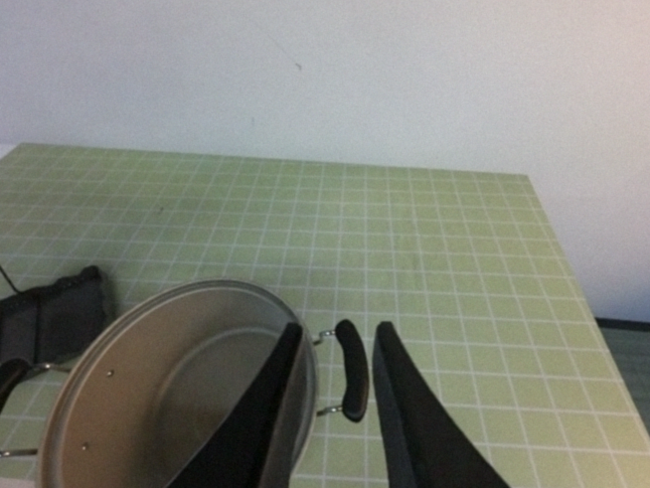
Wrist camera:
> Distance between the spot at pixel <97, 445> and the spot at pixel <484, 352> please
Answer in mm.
447 millimeters
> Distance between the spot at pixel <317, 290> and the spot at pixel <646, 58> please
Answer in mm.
614 millimeters
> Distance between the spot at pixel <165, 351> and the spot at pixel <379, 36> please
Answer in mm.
544 millimeters
